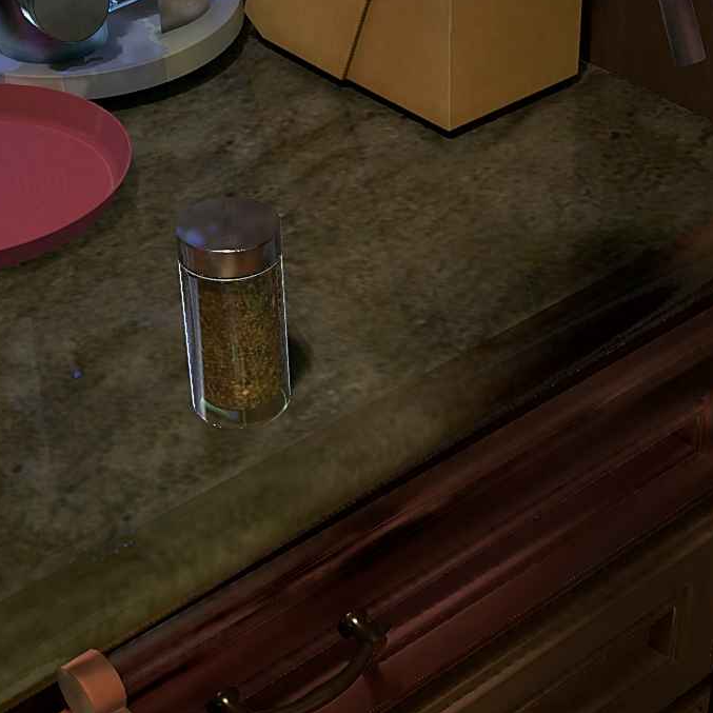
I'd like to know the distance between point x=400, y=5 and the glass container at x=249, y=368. Roughly 29.3 cm
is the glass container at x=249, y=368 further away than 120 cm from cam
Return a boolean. False
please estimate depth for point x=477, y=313 Roughly 80.0 cm
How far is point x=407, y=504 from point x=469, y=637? Roughly 11.5 cm
